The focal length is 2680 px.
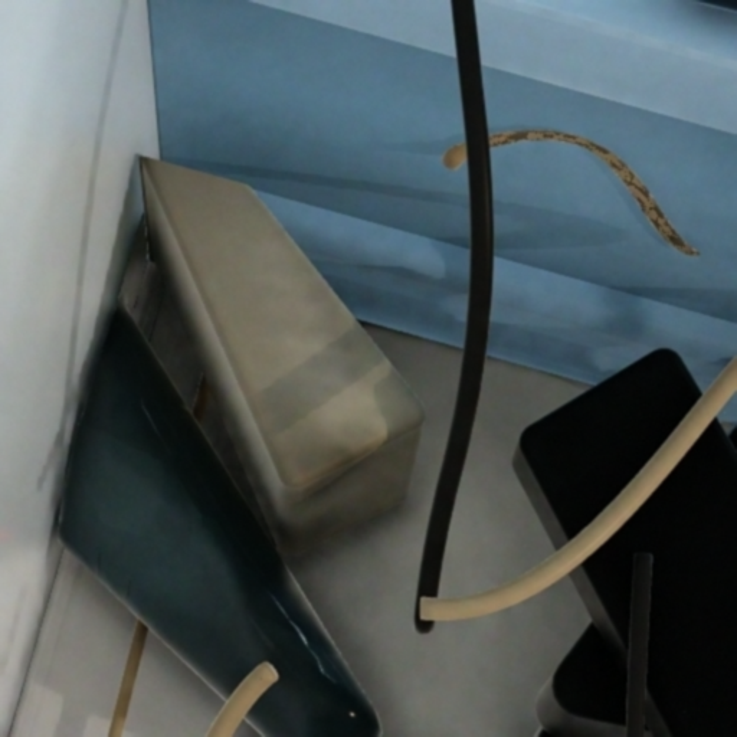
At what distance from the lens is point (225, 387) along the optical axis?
2.841 ft

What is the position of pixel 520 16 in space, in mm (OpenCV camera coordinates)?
(40, -93, 709)

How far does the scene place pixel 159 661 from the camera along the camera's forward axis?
894 millimetres

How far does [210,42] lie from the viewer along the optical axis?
0.802 metres

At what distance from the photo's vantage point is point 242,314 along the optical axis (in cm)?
82.6

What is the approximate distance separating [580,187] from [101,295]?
0.156 metres

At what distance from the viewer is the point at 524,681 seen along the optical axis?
897 mm

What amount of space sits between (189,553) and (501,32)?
0.220 m

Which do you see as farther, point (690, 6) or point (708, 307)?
point (708, 307)

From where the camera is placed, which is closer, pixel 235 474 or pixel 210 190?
pixel 210 190

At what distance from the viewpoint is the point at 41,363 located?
29.97 inches

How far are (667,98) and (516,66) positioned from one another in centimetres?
4.2

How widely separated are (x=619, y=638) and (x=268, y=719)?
133 millimetres

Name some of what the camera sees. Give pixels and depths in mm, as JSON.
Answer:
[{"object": "beige rectangular block", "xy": [272, 353], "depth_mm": 822}]

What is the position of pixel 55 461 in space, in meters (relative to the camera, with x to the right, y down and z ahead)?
(-0.098, 0.029, 0.840)

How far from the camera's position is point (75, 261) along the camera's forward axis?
2.551 ft

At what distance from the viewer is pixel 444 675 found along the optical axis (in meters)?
0.897
